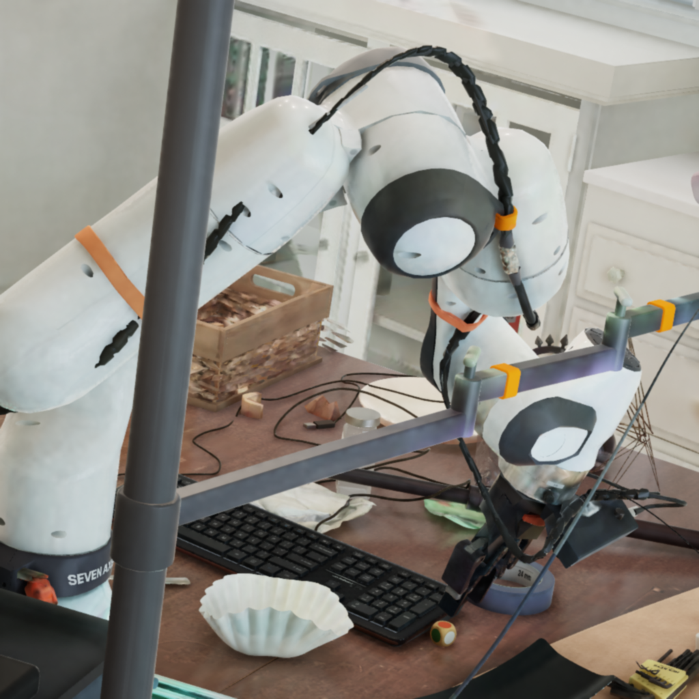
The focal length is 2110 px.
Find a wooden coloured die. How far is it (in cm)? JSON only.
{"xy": [439, 629], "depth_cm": 228.5}
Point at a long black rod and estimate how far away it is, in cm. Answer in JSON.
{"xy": [424, 489], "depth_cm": 258.9}
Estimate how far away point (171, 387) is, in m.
1.324
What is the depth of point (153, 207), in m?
1.743
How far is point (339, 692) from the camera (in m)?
2.163
